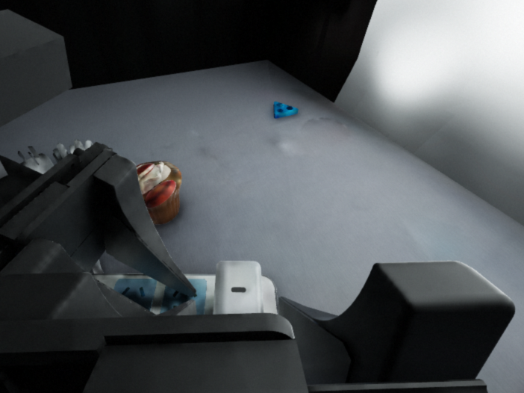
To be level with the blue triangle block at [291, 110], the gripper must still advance 36.5 centimetres.
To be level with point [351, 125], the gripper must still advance 33.6 centimetres.
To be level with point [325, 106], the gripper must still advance 40.2 centimetres.
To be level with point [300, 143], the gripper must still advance 28.2 centimetres.
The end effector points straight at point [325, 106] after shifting 18.7 centimetres right and 7.1 centimetres up.
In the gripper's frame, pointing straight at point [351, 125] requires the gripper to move up.
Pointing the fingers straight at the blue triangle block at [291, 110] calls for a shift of 11.0 centimetres right and 6.7 centimetres up.
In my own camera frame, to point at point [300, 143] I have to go up.
